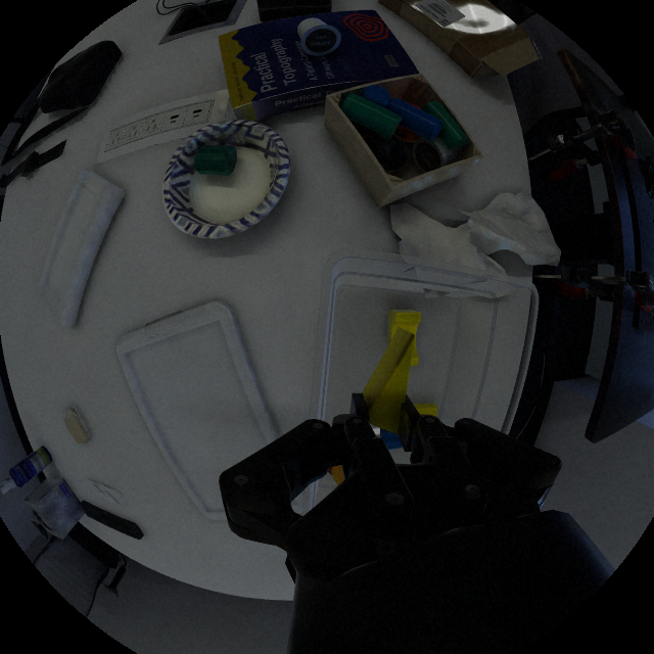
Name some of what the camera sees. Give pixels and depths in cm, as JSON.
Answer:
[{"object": "cardboard box", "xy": [471, 72], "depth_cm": 22.8}, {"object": "yellow ramp", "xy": [381, 404], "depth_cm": 14.3}, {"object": "white plastic lid", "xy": [186, 389], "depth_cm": 30.0}, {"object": "patterned bowl", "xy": [244, 199], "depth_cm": 27.0}, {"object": "crumpled white tissue", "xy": [512, 223], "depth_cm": 26.0}]

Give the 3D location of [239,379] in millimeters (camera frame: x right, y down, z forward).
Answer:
(-106, 64, 299)

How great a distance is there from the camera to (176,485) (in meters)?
0.333

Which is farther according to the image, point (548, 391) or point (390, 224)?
point (548, 391)

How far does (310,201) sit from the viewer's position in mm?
275

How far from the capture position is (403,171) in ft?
0.881

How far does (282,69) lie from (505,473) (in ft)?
1.382

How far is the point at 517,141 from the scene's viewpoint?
26.3 cm

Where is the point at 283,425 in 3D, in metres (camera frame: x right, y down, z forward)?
(-0.056, 0.128, 0.318)

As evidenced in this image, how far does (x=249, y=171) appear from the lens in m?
0.264

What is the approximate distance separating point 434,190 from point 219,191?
266 millimetres

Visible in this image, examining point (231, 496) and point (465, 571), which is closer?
point (465, 571)

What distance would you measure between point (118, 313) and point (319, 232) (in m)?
0.300

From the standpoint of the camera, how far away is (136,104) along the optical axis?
229 mm

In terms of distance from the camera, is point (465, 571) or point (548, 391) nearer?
point (465, 571)

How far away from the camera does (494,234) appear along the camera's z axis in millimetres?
234

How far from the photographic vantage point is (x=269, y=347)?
0.986 ft

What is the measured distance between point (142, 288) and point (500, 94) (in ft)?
2.122
